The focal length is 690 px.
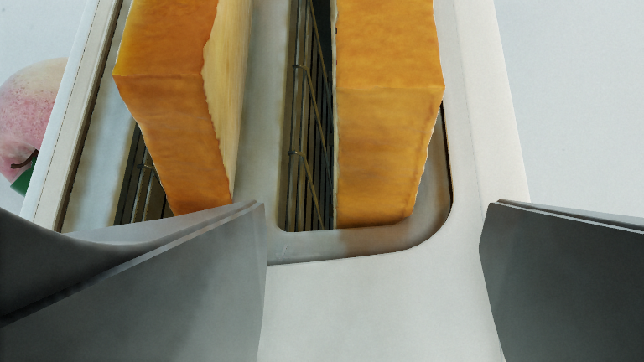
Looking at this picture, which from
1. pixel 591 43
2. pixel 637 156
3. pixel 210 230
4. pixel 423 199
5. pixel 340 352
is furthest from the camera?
pixel 591 43

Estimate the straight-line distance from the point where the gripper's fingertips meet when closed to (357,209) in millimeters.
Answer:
38

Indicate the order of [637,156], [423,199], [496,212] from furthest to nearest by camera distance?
[637,156], [423,199], [496,212]

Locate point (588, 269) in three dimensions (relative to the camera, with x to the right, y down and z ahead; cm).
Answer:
(2.8, 0.9, 7.1)

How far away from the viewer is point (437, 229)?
14.9cm

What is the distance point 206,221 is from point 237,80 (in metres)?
0.107

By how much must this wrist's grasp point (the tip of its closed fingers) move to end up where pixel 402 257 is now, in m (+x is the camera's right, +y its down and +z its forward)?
(0.008, 0.009, 0.028)

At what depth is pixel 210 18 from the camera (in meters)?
0.132

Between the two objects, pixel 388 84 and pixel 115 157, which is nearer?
pixel 388 84

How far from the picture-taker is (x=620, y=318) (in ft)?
0.212

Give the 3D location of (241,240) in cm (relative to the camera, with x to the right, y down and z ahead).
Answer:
(-1.0, 0.7, 8.2)

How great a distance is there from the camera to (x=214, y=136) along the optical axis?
0.142 metres

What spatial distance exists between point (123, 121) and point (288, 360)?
0.086m

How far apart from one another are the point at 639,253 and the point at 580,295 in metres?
0.014

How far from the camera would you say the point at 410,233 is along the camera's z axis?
0.493 ft

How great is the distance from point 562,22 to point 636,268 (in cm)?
36.6

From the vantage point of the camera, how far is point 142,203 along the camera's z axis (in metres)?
0.194

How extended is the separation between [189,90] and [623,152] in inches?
10.75

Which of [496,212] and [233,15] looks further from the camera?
[233,15]

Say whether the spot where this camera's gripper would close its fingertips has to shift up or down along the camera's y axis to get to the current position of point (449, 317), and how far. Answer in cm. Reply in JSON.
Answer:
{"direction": "down", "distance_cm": 1.9}

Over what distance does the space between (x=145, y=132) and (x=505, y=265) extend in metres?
0.080

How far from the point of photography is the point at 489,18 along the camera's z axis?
186 millimetres

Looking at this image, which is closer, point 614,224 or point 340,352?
point 614,224

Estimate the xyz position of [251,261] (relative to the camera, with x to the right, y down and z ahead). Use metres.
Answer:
(-0.009, 0.011, 0.092)

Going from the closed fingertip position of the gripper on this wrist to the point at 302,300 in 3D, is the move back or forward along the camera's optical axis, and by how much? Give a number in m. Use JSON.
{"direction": "forward", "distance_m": 0.025}

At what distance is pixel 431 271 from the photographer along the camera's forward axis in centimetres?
13.8

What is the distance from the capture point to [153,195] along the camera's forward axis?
7.97 inches
